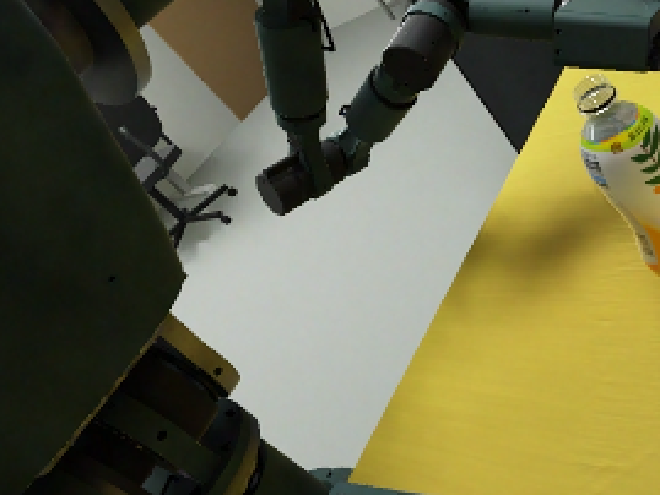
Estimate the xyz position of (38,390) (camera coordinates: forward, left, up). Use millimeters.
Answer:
(468, 177, -87)

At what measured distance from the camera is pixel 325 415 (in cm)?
199.9

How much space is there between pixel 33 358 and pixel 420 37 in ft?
1.208

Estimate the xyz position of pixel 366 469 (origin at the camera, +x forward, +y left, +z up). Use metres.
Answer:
(0.624, -0.042, -0.204)

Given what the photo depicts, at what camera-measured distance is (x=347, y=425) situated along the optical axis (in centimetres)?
189.7

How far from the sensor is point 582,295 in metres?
0.569

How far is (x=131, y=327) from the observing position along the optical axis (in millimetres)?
507

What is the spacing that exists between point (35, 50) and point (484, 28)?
0.348 m

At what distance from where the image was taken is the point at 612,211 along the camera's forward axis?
2.010 ft

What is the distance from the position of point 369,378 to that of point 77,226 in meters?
1.578

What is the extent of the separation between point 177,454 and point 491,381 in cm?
26.9

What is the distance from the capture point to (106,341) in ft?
1.623

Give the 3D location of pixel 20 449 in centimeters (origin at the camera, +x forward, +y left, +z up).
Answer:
(46.7, 18.4, -12.3)

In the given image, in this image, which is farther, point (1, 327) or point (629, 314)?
point (629, 314)

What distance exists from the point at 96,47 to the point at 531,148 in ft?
1.714

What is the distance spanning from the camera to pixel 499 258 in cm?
69.2

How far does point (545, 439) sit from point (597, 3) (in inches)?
13.82

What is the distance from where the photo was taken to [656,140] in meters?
0.403

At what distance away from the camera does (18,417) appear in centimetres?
46.2
